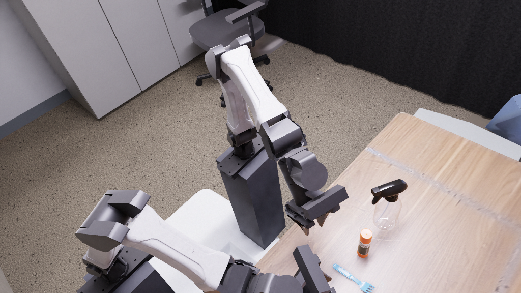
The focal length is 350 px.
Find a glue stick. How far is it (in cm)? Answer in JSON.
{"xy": [365, 249], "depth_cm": 84.0}
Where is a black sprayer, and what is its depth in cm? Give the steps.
Location: (379, 192)
Edges: (373, 198), (407, 186)
Apparent size = √((407 − 373)² + (198 − 186)²) = 36 px
True size ≈ 8.0 cm
Distance from the camera = focal length × true size ÷ apparent size = 350 × 8.0 ÷ 36 = 77.8 cm
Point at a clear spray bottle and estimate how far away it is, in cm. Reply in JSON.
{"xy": [382, 215], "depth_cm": 85.8}
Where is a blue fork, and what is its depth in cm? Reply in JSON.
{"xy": [339, 268], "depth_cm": 86.1}
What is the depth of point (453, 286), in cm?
80.6
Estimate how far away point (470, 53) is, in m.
2.050
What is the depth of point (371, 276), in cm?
84.3
